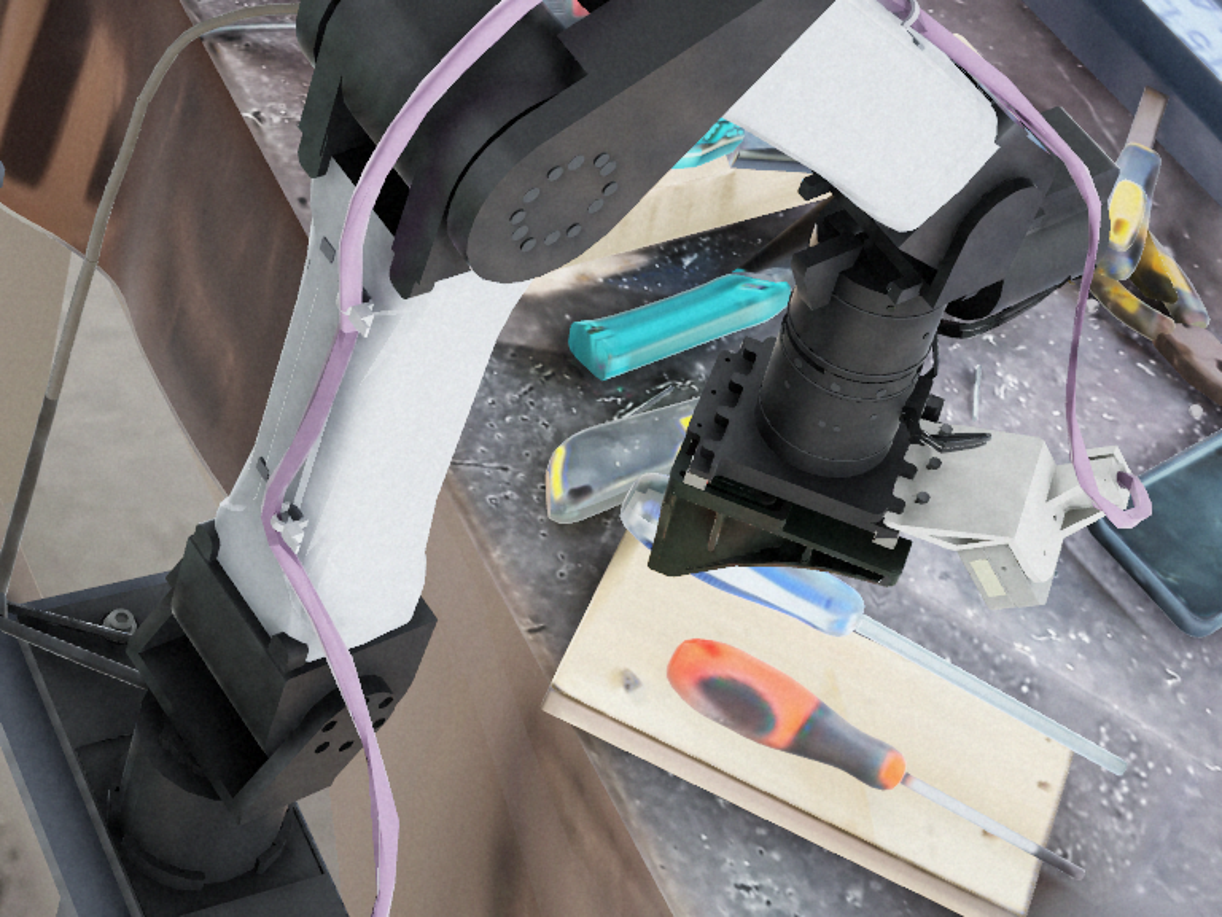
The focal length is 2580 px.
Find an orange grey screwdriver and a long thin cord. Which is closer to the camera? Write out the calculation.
Orange grey screwdriver: at (762, 690), depth ≈ 107.1 cm
Long thin cord: at (40, 427), depth ≈ 153.6 cm
Compare the depths: 107.1 < 153.6
Closer: orange grey screwdriver
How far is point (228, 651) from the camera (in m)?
0.887
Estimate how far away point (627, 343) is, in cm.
121.0
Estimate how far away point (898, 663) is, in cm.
113.9
